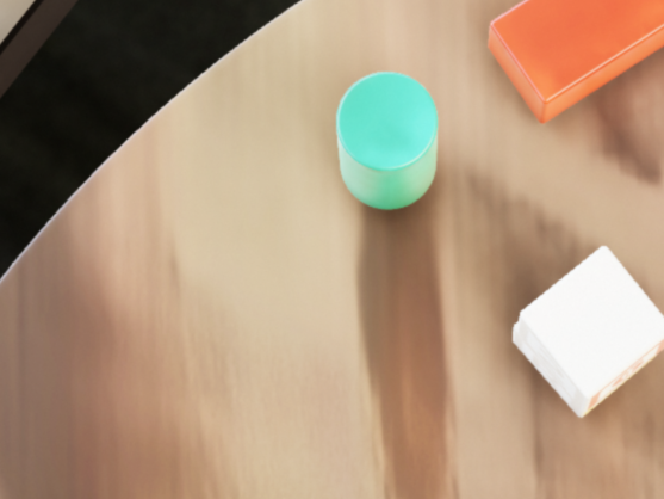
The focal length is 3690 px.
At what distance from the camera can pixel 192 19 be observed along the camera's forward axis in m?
2.150

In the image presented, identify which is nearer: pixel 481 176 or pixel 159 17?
pixel 481 176

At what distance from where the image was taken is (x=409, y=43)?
1.086m

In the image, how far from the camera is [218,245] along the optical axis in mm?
1077

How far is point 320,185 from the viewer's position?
1.080 meters

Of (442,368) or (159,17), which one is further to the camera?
(159,17)

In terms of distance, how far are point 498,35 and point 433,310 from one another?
0.273ft

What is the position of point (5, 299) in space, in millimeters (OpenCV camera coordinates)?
(-95, 14, 1076)

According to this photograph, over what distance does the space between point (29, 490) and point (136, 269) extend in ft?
0.234

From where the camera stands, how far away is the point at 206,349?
1072mm

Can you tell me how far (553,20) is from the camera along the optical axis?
41.52 inches

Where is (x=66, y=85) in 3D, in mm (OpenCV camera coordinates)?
(-155, -95, 2147)

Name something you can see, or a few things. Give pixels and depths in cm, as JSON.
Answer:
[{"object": "green cylinder", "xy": [376, 115], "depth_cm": 102.1}, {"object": "white block", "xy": [590, 312], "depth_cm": 101.0}, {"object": "rectangular block", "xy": [533, 43], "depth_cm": 105.4}]

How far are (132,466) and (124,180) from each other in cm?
8.4

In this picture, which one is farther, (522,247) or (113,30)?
(113,30)

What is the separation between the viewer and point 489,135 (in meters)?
1.081

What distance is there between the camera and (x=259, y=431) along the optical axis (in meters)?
1.068

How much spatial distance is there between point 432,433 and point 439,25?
0.121m
